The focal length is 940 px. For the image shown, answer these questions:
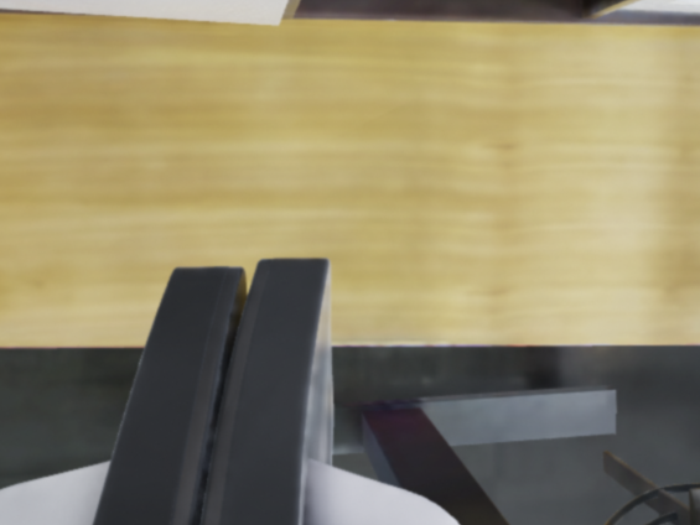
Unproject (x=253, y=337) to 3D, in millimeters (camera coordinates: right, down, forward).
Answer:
(-8, 6, 80)

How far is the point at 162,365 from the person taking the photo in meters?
0.08

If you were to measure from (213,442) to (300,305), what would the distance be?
0.058ft

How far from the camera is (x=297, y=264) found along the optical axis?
89mm

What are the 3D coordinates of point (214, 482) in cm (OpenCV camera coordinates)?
(-0.9, 1.5, 6.6)

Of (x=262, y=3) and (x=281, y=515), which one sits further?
(x=262, y=3)

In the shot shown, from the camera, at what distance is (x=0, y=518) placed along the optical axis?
68 mm

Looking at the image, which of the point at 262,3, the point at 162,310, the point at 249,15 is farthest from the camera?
the point at 249,15

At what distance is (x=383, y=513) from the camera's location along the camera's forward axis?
68 mm

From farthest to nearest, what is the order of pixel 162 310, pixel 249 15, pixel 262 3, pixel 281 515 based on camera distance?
1. pixel 249 15
2. pixel 262 3
3. pixel 162 310
4. pixel 281 515

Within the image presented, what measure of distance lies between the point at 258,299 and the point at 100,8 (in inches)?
30.88

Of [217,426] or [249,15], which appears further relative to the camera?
[249,15]

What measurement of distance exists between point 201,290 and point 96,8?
784 mm

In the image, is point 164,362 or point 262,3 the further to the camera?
point 262,3

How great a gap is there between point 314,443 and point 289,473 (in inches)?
0.53

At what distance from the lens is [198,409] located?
0.237ft

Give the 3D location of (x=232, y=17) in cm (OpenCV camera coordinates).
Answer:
(-10.4, -21.6, 83.5)

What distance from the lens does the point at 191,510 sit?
0.210 feet

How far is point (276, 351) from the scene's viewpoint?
7.9 cm

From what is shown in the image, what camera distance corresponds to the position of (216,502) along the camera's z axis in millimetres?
64

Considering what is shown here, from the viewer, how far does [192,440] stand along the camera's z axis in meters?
0.07
